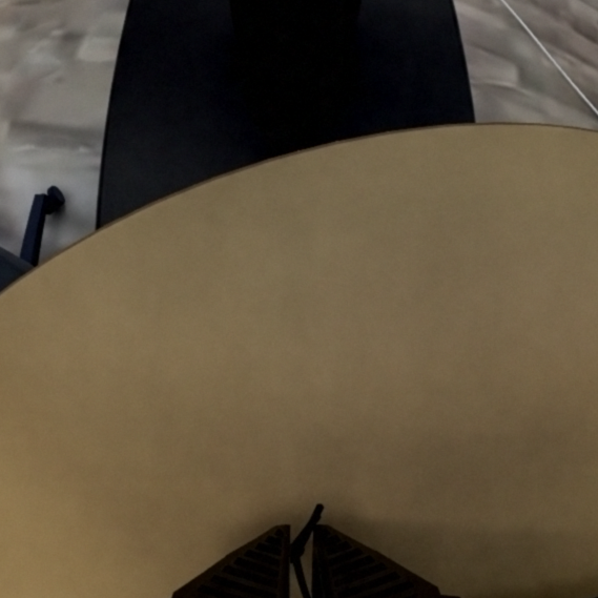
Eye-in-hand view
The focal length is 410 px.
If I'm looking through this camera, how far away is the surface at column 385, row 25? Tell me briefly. The depth is 535 mm.
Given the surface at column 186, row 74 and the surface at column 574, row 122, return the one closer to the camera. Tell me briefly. The surface at column 186, row 74 is the nearer one.
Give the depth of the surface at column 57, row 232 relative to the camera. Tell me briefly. Approximately 826 mm.
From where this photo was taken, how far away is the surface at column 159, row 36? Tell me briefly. Close to 522 mm.
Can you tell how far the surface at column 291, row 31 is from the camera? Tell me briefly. 412 mm or so.
